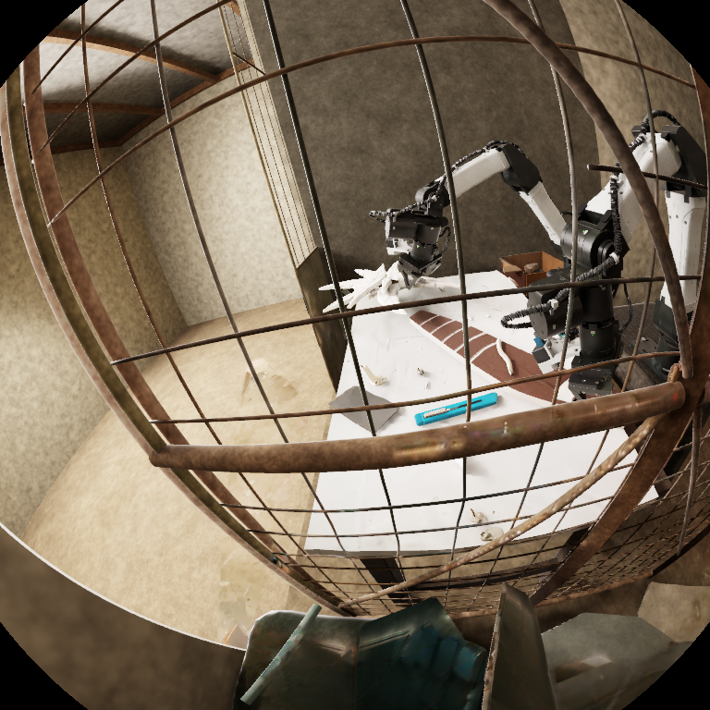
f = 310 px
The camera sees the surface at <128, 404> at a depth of 7.4 inches.
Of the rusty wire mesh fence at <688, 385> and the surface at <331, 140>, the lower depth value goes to the rusty wire mesh fence at <688, 385>.
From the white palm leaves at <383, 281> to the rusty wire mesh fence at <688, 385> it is 29.3 inches.
